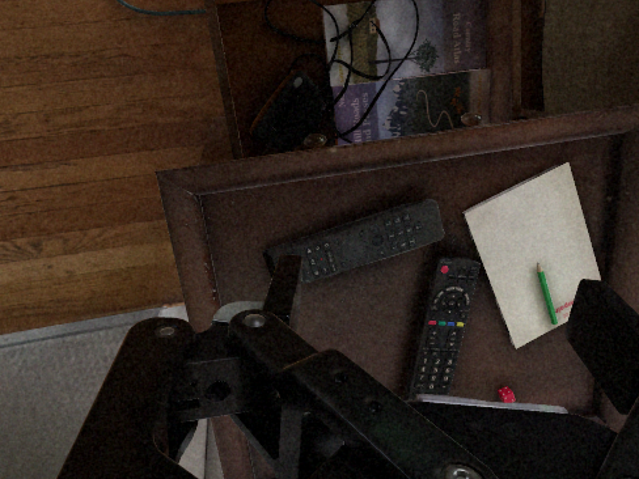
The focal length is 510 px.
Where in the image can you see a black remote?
[427, 380]

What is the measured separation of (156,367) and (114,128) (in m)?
1.083

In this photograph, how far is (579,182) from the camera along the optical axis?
1.805 ft

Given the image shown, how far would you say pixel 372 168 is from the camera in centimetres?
49.1

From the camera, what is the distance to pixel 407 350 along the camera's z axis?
22.98 inches

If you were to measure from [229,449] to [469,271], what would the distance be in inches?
12.76

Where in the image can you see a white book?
[533,224]

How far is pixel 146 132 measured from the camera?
1.084 metres

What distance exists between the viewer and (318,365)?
95 millimetres

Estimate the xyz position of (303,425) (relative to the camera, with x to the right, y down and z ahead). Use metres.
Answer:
(-0.003, 0.035, 0.096)

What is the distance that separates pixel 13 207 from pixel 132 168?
0.262 meters

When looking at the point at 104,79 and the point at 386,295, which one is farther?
the point at 104,79

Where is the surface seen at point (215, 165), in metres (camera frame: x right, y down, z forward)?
(-0.092, -0.066, 0.450)

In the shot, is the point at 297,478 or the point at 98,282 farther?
the point at 98,282

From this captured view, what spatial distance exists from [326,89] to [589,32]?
2.032ft

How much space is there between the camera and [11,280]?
1137 mm

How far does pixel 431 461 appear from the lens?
7.6 cm

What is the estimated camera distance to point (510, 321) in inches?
22.90

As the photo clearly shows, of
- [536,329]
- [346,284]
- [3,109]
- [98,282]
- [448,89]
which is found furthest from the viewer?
[98,282]

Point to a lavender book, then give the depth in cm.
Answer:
(451, 39), 67.3 cm
